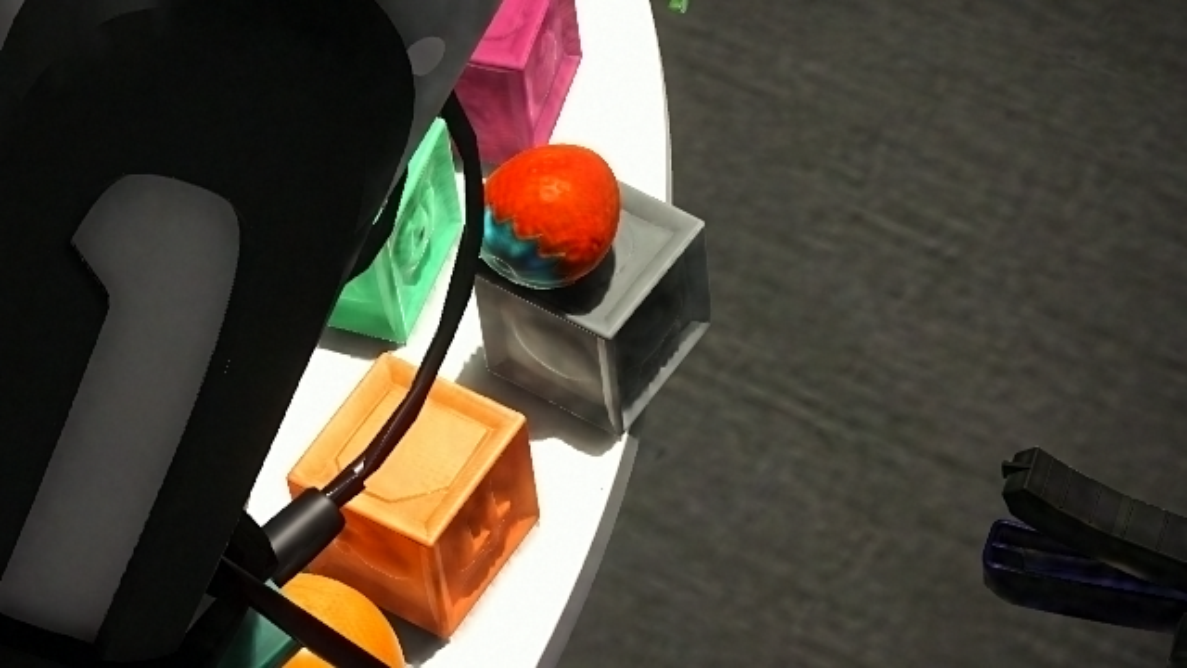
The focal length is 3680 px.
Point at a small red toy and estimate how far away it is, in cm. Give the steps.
Position in the image: (577, 208)
Edge pixels: (547, 289), (555, 144)
Span in the image = √((555 - 547)² + (289 - 144)²) = 145 px
True span ≈ 4.4 cm
Depth = focal length × true span / span in the image = 3680 × 4.4 / 145 = 111.7 cm
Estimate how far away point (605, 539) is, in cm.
116.6
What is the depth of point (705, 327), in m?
1.196
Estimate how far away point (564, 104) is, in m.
1.263
